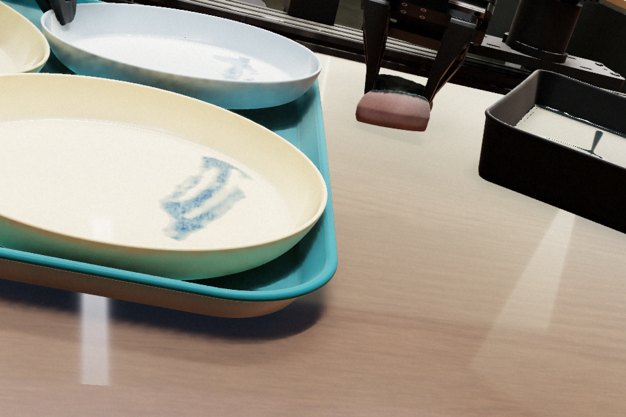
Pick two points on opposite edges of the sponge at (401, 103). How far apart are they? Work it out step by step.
True size ≈ 5.0 cm
Edge pixels: (363, 95), (431, 110)
Apparent size = √((431 − 363)² + (110 − 95)²) = 70 px
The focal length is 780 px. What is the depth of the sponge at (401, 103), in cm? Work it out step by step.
Distance = focal length × true size / apparent size = 780 × 5.0 / 70 = 55.7 cm
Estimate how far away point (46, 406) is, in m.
0.238
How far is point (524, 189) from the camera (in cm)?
53.3
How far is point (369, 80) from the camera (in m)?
0.598
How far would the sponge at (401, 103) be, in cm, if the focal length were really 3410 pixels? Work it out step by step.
Distance = focal length × true size / apparent size = 3410 × 5.0 / 70 = 243.6 cm
